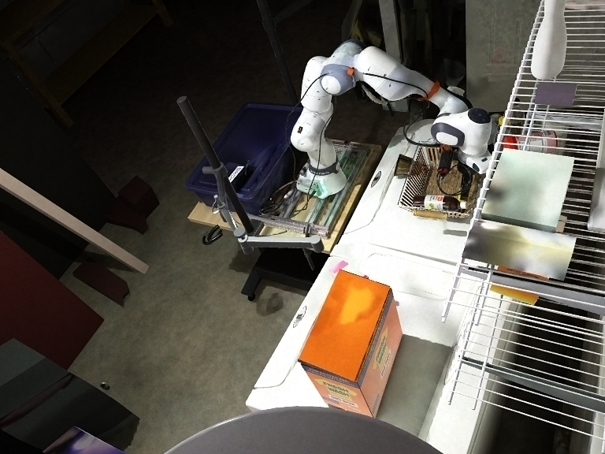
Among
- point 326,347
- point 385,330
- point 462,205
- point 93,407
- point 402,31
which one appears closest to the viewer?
point 326,347

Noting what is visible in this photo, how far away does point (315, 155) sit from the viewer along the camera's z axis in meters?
1.965

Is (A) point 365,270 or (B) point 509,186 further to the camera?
(A) point 365,270

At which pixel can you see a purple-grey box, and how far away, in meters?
(548, 91), 1.002 meters

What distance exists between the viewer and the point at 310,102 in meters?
1.747

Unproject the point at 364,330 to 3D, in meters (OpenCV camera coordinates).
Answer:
(0.158, 0.265, 1.268)

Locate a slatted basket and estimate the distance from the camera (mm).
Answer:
(439, 215), 1611 mm

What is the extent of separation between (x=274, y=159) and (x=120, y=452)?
154.4 cm

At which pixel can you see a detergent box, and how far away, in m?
(349,348), 1.243 m

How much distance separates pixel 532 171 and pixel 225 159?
5.234 ft

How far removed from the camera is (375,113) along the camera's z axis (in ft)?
11.989

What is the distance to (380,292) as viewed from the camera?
1329 mm

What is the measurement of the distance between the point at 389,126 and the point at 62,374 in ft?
8.374

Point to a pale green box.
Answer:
(532, 204)

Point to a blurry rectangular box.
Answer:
[515, 247]

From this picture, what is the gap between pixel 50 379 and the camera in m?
2.026

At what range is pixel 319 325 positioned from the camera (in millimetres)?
1284

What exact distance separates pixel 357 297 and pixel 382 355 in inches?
7.15

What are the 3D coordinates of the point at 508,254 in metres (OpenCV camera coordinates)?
(0.333, 0.045, 0.801)

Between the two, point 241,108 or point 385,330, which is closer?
point 385,330

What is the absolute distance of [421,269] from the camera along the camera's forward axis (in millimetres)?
1655

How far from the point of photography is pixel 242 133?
2.358 metres

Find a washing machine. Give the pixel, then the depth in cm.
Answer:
[309, 308], 173.6 cm
